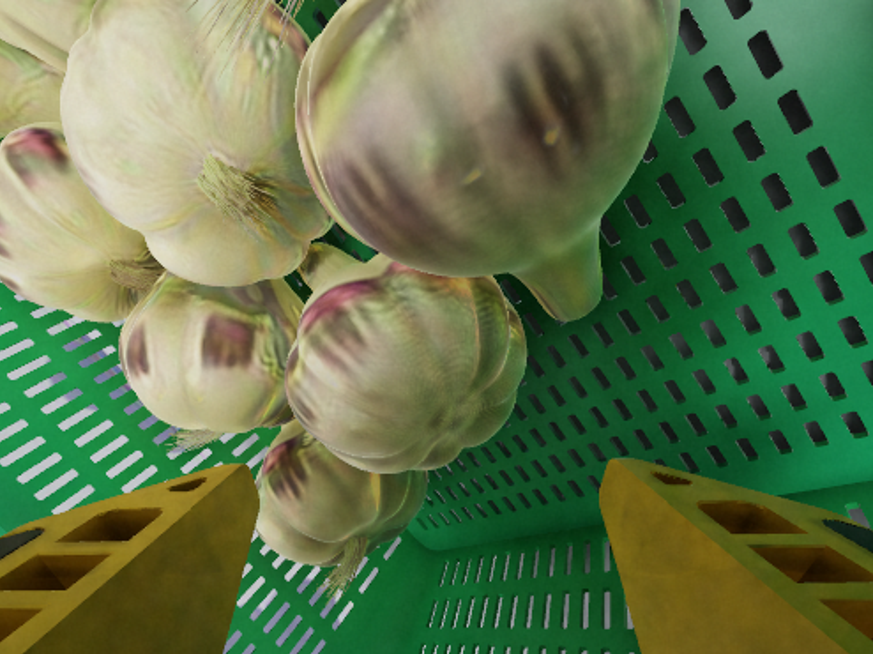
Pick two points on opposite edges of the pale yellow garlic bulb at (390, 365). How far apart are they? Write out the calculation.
Actual span ≈ 5.4 cm
Edge pixels: (291, 347), (517, 388)
Apparent span = √((517 - 291)² + (388 - 347)²) = 230 px
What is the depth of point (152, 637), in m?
0.065
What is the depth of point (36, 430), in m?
0.144
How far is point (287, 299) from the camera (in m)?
0.139
